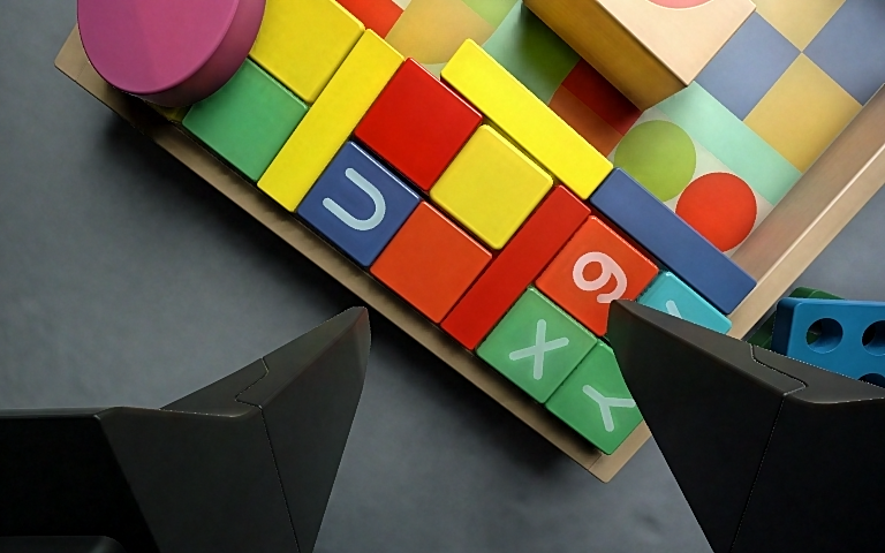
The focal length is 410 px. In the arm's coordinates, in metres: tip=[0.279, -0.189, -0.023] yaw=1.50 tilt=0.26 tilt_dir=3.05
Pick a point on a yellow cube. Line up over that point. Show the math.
Yellow cube: pixel (468, 187)
Going straight down, the gripper lands at: (481, 304)
Gap right in the picture ≈ -0.004 m
Gap up in the picture ≈ 0.037 m
Picture right, in the arm's axes = (cos(yaw), sin(yaw)) = (cos(1.50), sin(1.50)) = (0.071, 0.997)
Picture up, in the arm's axes = (-sin(yaw), cos(yaw)) = (-0.997, 0.071)
Move = gap right × picture right + gap up × picture up = -0.004 × (0.071, 0.997) + 0.037 × (-0.997, 0.071) = (-0.037, -0.001) m
New position = tip + move = (0.279, -0.189) + (-0.037, -0.001) = (0.242, -0.190) m
Distance to move = √((-0.037)² + (-0.001)²) = 0.037 m
Lined up already (within 0.02 m)? 0.037 ≥ 0.02, so no
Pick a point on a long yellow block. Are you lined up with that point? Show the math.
Long yellow block: pixel (311, 139)
Going straight down, the gripper lands at: (481, 304)
Gap right in the picture ≈ -0.052 m
Gap up in the picture ≈ 0.053 m
Picture right, in the arm's axes = (cos(yaw), sin(yaw)) = (cos(1.50), sin(1.50)) = (0.071, 0.997)
Picture up, in the arm's axes = (-sin(yaw), cos(yaw)) = (-0.997, 0.071)
Move = gap right × picture right + gap up × picture up = -0.052 × (0.071, 0.997) + 0.053 × (-0.997, 0.071) = (-0.057, -0.048) m
New position = tip + move = (0.279, -0.189) + (-0.057, -0.048) = (0.222, -0.237) m
Distance to move = √((-0.057)² + (-0.048)²) = 0.075 m
Lined up (within 0.02 m)? 0.075 ≥ 0.02, so no
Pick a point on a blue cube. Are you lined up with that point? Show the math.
Blue cube: pixel (363, 194)
Going straight down, the gripper lands at: (481, 304)
Gap right in the picture ≈ -0.037 m
Gap up in the picture ≈ 0.036 m
Picture right, in the arm's axes = (cos(yaw), sin(yaw)) = (cos(1.50), sin(1.50)) = (0.071, 0.997)
Picture up, in the arm's axes = (-sin(yaw), cos(yaw)) = (-0.997, 0.071)
Move = gap right × picture right + gap up × picture up = -0.037 × (0.071, 0.997) + 0.036 × (-0.997, 0.071) = (-0.039, -0.034) m
New position = tip + move = (0.279, -0.189) + (-0.039, -0.034) = (0.240, -0.223) m
Distance to move = √((-0.039)² + (-0.034)²) = 0.052 m
Lined up (within 0.02 m)? 0.052 ≥ 0.02, so no
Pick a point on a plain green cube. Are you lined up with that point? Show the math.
Plain green cube: pixel (257, 103)
Going straight down, the gripper lands at: (481, 304)
Gap right in the picture ≈ -0.068 m
Gap up in the picture ≈ 0.064 m
Picture right, in the arm's axes = (cos(yaw), sin(yaw)) = (cos(1.50), sin(1.50)) = (0.071, 0.997)
Picture up, in the arm's axes = (-sin(yaw), cos(yaw)) = (-0.997, 0.071)
Move = gap right × picture right + gap up × picture up = -0.068 × (0.071, 0.997) + 0.064 × (-0.997, 0.071) = (-0.069, -0.063) m
New position = tip + move = (0.279, -0.189) + (-0.069, -0.063) = (0.210, -0.252) m
Distance to move = √((-0.069)² + (-0.063)²) = 0.093 m
Lined up (within 0.02 m)? 0.093 ≥ 0.02, so no
